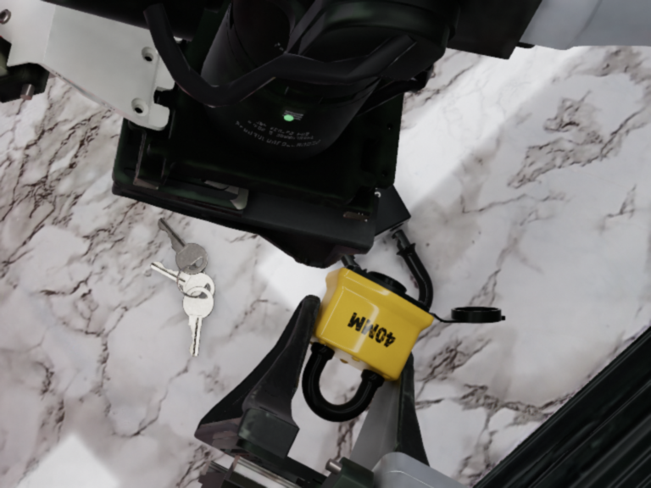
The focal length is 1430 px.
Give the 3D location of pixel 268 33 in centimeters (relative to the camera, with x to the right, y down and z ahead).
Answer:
(-1.8, -6.6, 44.7)

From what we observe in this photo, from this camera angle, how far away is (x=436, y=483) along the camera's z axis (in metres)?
0.502

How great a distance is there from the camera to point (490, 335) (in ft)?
2.708

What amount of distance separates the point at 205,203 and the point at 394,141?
0.076 m

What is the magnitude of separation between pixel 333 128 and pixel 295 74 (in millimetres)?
124

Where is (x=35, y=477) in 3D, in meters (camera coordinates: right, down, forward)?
(-0.163, 0.131, 0.803)

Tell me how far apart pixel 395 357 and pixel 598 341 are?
0.229 m

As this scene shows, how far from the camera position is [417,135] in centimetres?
84.9

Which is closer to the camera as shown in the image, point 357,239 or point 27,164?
point 357,239

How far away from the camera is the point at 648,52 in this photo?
863mm

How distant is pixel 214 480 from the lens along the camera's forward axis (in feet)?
1.936

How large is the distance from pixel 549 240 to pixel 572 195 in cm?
3.1

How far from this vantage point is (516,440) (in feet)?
2.669

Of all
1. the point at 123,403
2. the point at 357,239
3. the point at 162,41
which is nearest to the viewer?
the point at 162,41

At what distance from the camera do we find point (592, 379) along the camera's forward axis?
2.709 feet

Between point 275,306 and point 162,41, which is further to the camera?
point 275,306

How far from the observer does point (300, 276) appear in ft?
2.723
